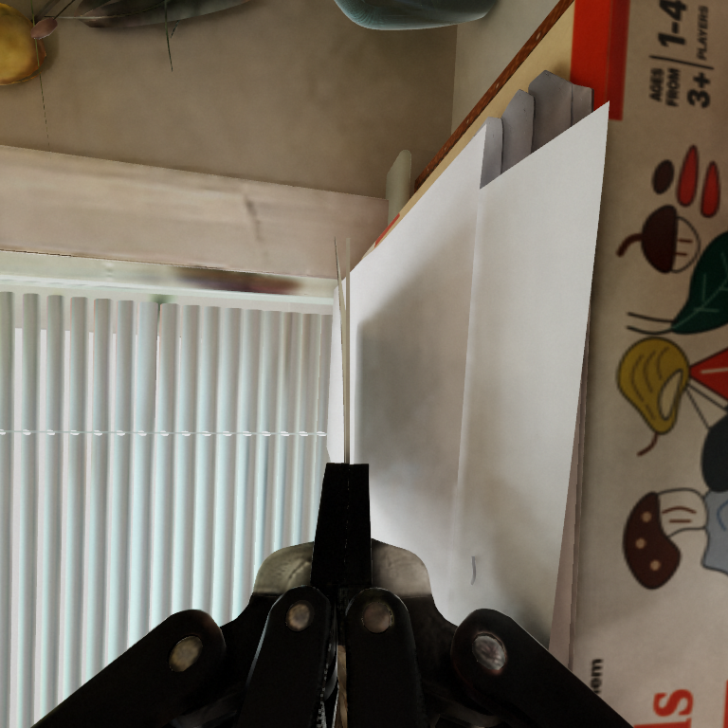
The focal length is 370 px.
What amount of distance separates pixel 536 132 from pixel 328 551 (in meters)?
0.118

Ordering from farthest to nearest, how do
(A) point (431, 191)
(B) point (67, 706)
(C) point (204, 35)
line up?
1. (C) point (204, 35)
2. (A) point (431, 191)
3. (B) point (67, 706)

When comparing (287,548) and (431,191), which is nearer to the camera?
(287,548)

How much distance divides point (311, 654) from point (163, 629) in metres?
0.026

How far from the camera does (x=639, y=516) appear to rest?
8.3cm

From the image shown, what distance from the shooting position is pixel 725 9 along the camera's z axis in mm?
84

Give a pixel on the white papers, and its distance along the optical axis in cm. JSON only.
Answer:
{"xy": [537, 129], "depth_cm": 10.0}

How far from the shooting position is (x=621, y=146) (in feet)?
0.266

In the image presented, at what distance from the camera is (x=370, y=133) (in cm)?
38.6

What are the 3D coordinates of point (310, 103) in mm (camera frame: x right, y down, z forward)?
(-53, -260, 372)

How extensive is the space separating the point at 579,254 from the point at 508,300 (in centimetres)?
2.1

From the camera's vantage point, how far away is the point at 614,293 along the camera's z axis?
0.268 ft

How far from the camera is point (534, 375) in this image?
0.074 meters

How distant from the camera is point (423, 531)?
0.409ft

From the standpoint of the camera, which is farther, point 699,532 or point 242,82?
point 242,82

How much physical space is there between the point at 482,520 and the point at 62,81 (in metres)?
0.474

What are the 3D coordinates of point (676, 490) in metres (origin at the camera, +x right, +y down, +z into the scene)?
(0.071, 0.029, 0.084)

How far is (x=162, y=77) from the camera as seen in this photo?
0.344 metres
